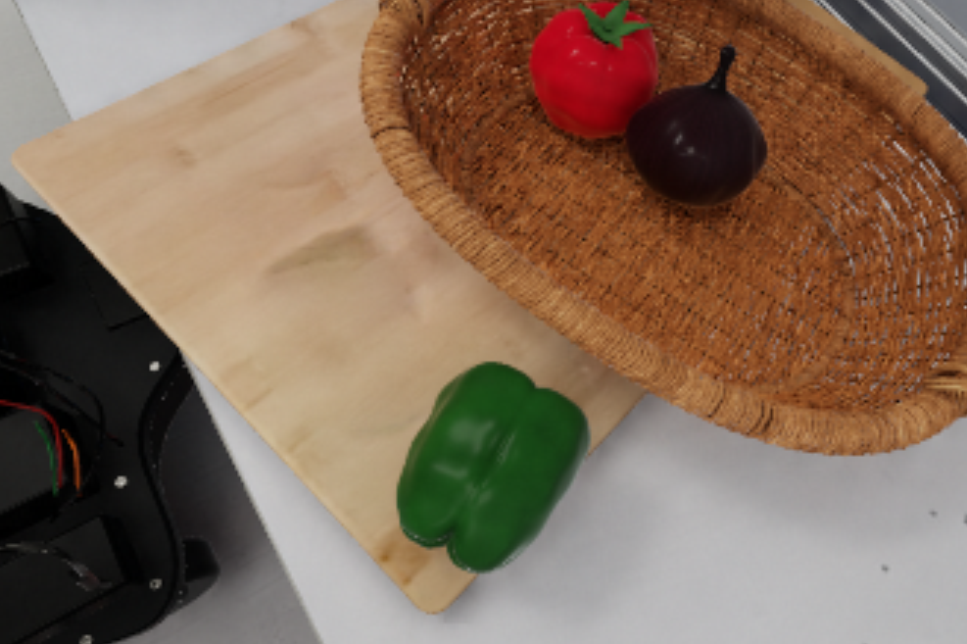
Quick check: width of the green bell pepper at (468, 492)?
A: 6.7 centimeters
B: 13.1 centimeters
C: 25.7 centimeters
A

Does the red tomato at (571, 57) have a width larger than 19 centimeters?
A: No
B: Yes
A

